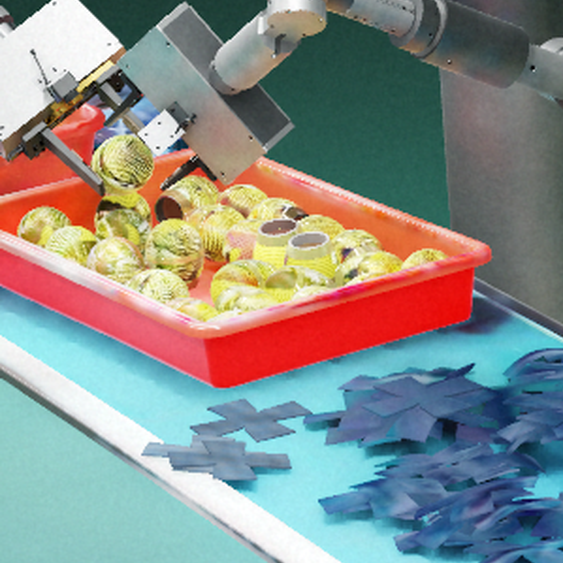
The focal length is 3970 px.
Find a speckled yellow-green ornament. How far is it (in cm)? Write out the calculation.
Pixel: (125, 168)
Opposite edges: (109, 137), (137, 190)
Size in the image = sqrt((137 - 109)^2 + (190 - 137)^2) = 60 px
True size ≈ 5.5 cm
Distance from the camera = focal length * true size / size in the image = 3970 * 5.5 / 60 = 363.9 cm
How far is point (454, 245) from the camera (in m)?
3.613
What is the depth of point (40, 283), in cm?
369.1
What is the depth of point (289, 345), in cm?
349.4
